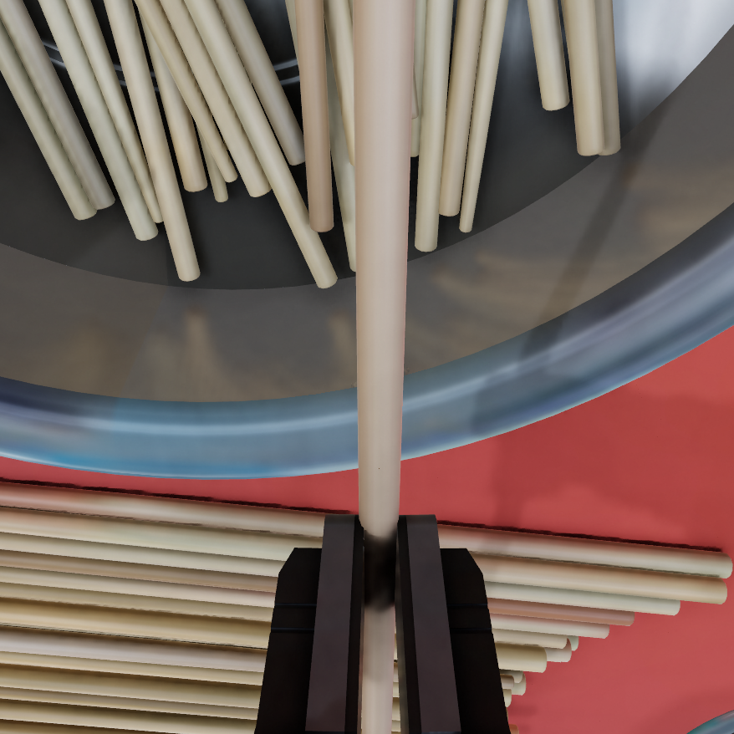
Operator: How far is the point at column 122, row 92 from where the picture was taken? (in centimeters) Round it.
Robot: 18 centimeters.
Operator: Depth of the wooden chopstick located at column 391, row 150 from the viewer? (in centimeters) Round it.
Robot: 7 centimeters.
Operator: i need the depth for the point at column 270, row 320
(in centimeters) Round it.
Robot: 21 centimeters.
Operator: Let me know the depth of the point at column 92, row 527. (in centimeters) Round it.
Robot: 19 centimeters.
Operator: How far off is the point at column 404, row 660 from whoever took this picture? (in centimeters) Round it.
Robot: 10 centimeters.
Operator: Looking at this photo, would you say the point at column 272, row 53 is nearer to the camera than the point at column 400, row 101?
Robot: No.
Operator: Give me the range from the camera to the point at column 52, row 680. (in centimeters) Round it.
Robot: 23 centimeters.
